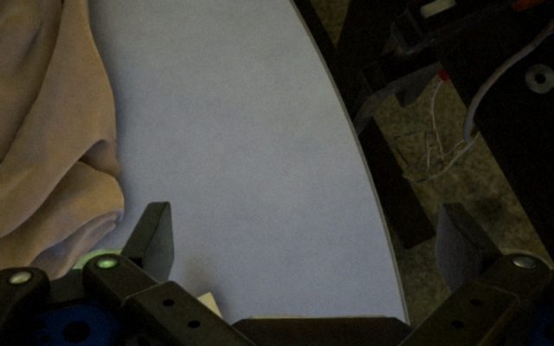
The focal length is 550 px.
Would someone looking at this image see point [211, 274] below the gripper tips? yes
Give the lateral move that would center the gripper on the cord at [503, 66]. right by 12.5 cm
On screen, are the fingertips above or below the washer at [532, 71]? below
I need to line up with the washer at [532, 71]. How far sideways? right by 15.2 cm
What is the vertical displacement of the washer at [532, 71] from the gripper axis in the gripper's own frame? up by 1.8 cm
